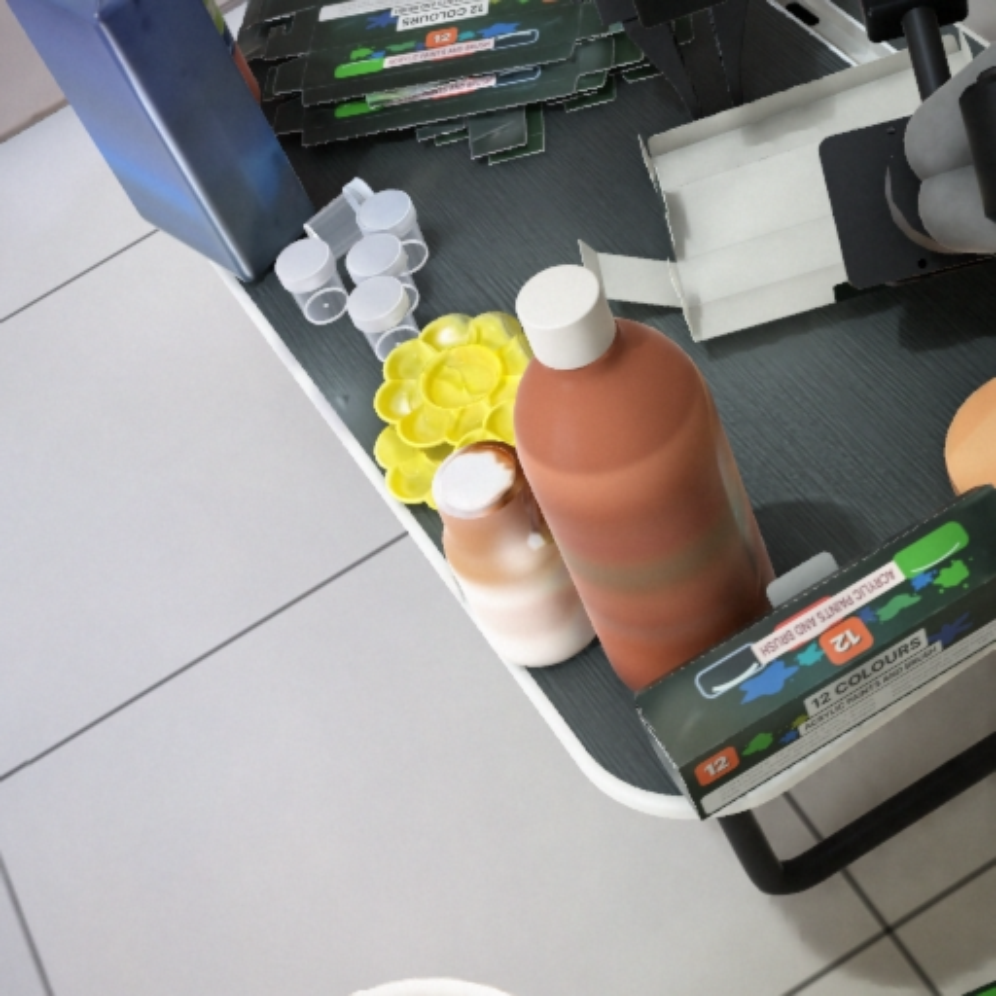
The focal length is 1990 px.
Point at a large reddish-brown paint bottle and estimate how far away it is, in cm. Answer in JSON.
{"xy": [646, 533], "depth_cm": 71.4}
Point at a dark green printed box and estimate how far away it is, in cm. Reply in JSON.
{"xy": [853, 662], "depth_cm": 74.8}
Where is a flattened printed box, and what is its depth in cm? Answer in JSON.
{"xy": [335, 115], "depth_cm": 109.8}
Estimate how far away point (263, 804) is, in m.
1.156
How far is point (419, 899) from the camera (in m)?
1.086
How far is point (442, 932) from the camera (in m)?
1.069
